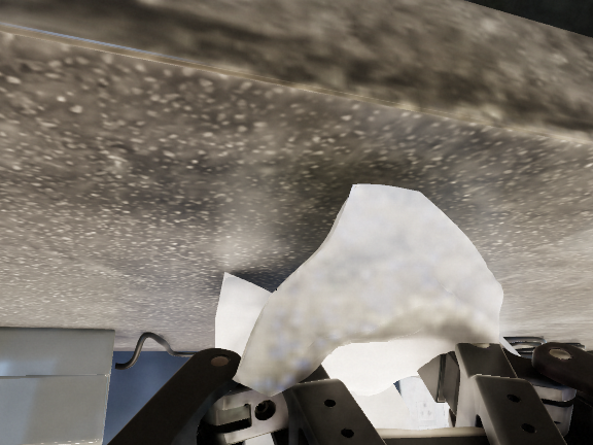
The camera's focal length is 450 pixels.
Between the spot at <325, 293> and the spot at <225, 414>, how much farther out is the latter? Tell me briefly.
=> 0.021 m.
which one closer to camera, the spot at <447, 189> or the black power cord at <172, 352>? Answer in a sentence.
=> The spot at <447, 189> is the nearer one.
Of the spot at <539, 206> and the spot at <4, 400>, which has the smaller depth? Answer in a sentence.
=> The closer one is the spot at <539, 206>.
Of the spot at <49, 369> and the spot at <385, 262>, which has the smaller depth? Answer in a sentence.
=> That would be the spot at <385, 262>.
